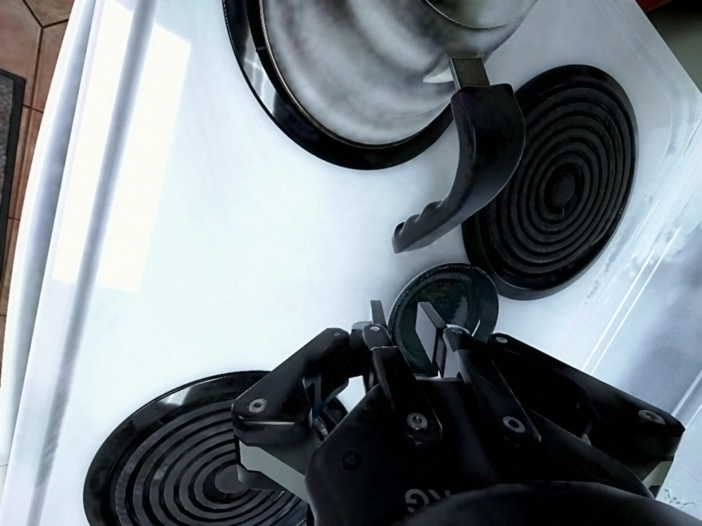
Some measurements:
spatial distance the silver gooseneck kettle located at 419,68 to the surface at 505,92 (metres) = 0.04
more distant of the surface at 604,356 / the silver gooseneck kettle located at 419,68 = surface at 604,356
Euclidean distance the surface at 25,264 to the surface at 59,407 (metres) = 0.12
